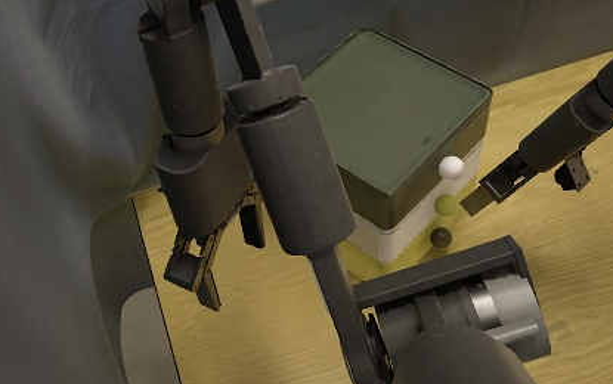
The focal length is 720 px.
Operator: What's the camera depth reading for the spot at pixel (x=334, y=287)?
Robot: 51.9 centimetres
Operator: What's the camera's distance to the spot at pixel (x=387, y=279)?
Robot: 55.2 centimetres
Operator: depth from camera for the spot at pixel (x=210, y=0)
Robot: 47.5 centimetres
Operator: Depth of the spot at pixel (x=452, y=312) from the viewer?
Robot: 52.9 centimetres
